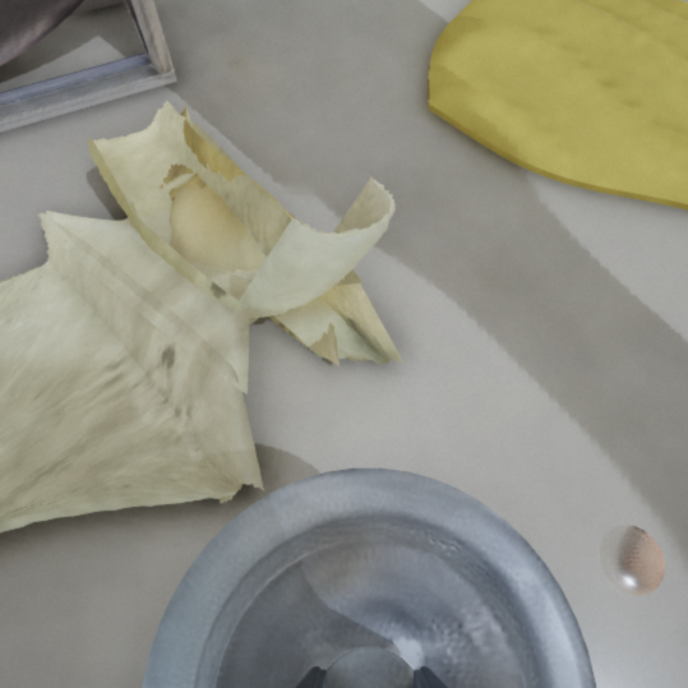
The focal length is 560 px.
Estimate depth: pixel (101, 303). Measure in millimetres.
around 227 millimetres
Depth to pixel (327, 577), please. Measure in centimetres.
around 11.5 centimetres
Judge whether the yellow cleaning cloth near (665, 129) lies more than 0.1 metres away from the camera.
yes
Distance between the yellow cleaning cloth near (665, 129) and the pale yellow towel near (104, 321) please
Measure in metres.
around 0.272 metres
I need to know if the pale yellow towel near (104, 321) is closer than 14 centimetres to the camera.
no
